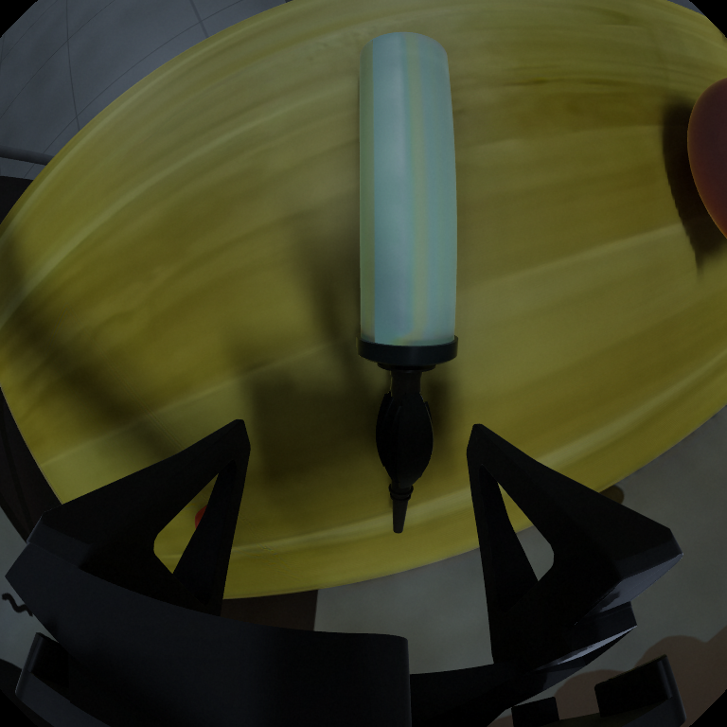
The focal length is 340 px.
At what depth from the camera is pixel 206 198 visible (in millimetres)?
174

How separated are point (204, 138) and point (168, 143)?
0.028 metres

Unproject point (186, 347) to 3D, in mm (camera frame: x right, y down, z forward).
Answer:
(-116, -10, 201)

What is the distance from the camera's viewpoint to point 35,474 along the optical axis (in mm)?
241

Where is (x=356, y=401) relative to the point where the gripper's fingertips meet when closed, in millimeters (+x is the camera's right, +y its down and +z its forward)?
(-2, -2, 96)

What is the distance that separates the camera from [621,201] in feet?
0.549

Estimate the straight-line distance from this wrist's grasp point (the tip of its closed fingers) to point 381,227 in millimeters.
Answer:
89

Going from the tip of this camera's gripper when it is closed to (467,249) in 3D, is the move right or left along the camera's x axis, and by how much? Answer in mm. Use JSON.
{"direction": "right", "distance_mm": 62}

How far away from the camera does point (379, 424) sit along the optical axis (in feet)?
0.622

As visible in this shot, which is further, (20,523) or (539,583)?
(20,523)

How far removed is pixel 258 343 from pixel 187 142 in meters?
0.143

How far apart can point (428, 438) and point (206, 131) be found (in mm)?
229

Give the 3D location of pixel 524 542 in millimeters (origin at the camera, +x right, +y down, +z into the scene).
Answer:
(134, 149, 231)

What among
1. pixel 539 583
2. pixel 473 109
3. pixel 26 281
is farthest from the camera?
pixel 26 281

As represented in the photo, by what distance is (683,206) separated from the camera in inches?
6.39

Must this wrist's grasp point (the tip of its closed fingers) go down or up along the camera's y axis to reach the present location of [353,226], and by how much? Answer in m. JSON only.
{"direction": "up", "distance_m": 0.103}

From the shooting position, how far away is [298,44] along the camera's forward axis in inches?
5.66

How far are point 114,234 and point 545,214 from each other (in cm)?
28.8

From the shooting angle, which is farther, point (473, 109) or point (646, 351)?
point (646, 351)

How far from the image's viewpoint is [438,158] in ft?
0.419

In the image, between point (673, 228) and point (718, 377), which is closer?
point (673, 228)

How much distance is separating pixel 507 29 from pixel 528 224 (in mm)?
152

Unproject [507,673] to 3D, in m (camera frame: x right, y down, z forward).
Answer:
(0.036, 0.077, 0.053)

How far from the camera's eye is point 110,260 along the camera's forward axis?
18.4 cm

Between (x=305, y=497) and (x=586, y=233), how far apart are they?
27.0 centimetres

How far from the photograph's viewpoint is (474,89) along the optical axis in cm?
15.2

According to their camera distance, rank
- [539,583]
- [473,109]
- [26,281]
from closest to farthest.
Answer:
[539,583] < [473,109] < [26,281]
